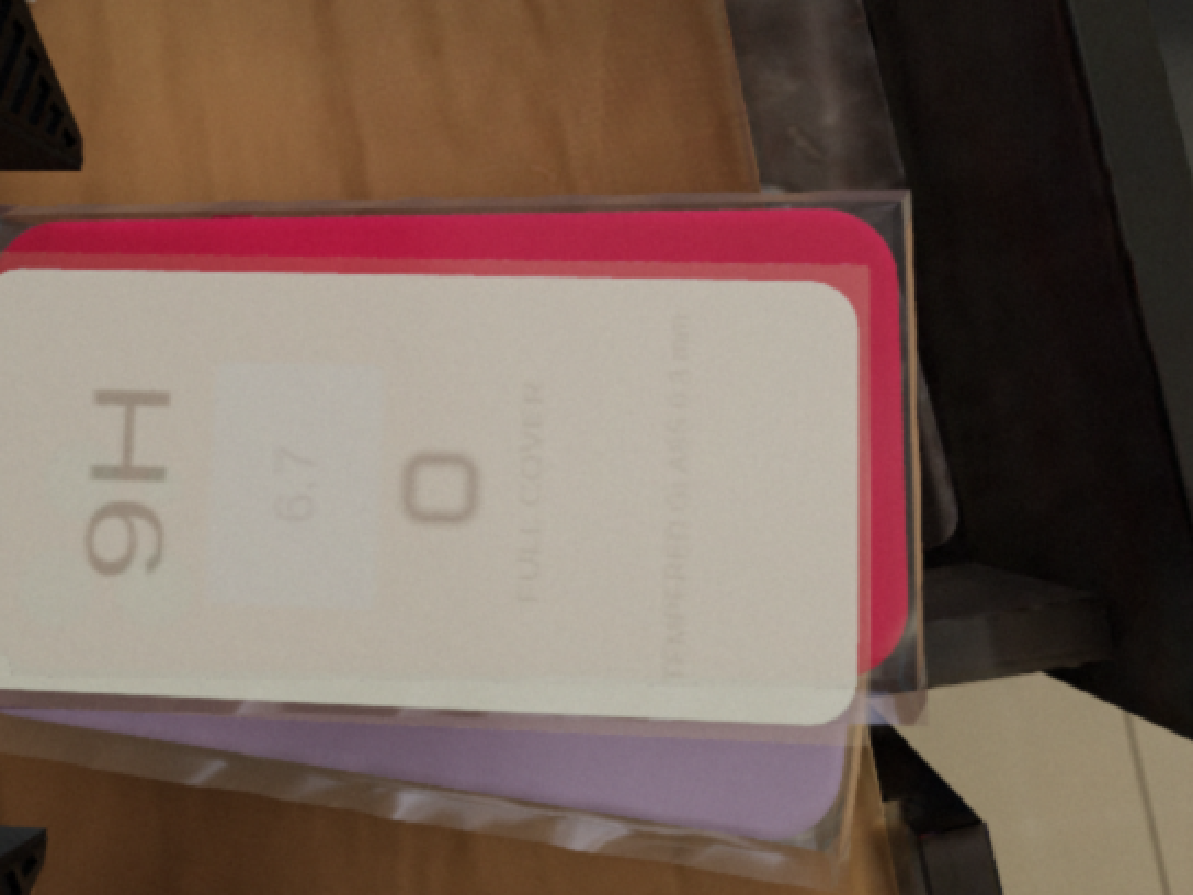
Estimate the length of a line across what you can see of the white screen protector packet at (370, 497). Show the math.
Physical size ≈ 8.0 cm
Opposite edges: (363, 723), (379, 258)
Size in pixels = √((379 - 363)² + (723 - 258)²) = 465 px
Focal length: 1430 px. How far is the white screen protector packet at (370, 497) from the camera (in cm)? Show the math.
Distance = focal length · physical size / size in pixels = 1430 · 8.0 / 465 = 24.6 cm
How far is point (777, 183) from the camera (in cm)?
41.3
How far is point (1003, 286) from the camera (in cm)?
34.8
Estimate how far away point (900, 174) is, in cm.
41.0
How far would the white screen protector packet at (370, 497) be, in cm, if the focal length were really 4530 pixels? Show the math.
Distance = focal length · physical size / size in pixels = 4530 · 8.0 / 465 = 77.9 cm
